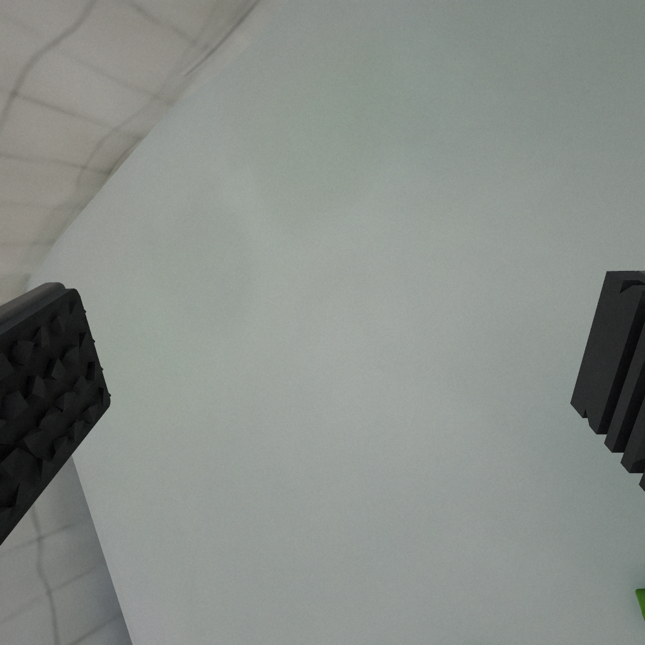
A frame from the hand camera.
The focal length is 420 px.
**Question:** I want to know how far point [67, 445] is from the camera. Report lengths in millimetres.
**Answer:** 62 millimetres

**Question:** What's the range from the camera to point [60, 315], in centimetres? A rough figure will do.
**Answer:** 6 centimetres

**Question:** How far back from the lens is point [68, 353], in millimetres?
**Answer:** 62 millimetres

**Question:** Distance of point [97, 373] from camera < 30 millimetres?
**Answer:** nope

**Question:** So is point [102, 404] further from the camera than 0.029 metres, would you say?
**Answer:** yep

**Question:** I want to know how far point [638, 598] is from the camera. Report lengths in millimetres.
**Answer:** 161 millimetres

